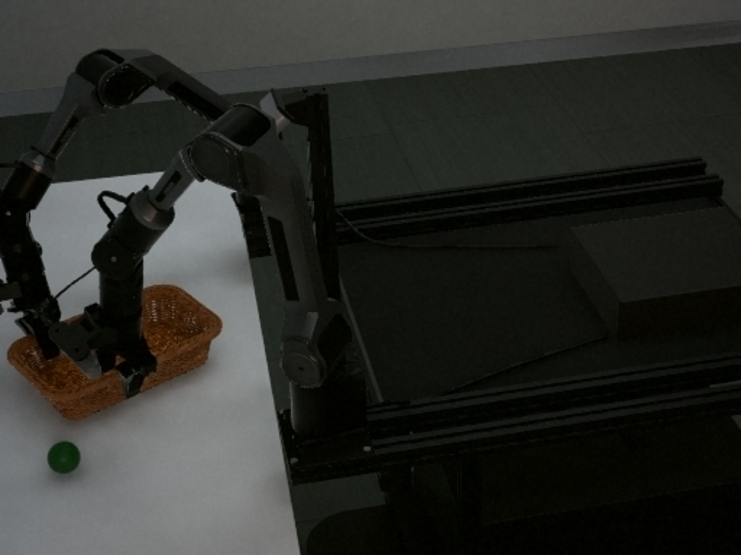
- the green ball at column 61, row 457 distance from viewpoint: 1.8 m.
